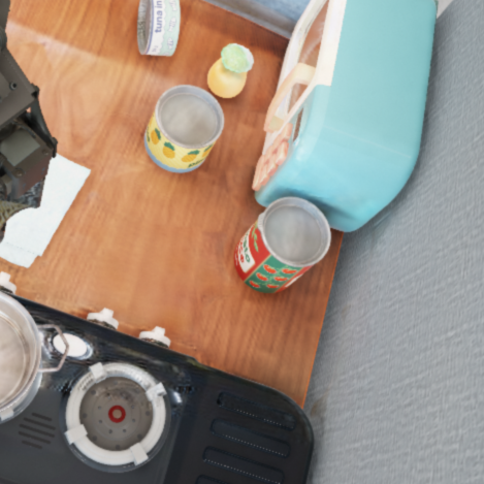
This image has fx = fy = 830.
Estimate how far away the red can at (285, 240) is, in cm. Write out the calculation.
Real span ≈ 10.1 cm
Edges: (244, 282), (318, 208)
Apparent span = √((318 - 244)² + (282 - 208)²) = 105 px
Depth = focal length × real span / apparent span = 830 × 10.1 / 105 = 79.8 cm
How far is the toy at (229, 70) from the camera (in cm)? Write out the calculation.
Real span ≈ 3.5 cm
Edges: (214, 63), (245, 78)
Apparent span = √((245 - 214)² + (78 - 63)²) = 34 px
Depth = focal length × real span / apparent span = 830 × 3.5 / 34 = 85.4 cm
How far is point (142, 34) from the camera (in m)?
0.854
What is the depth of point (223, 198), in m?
0.812
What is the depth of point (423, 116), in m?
0.721
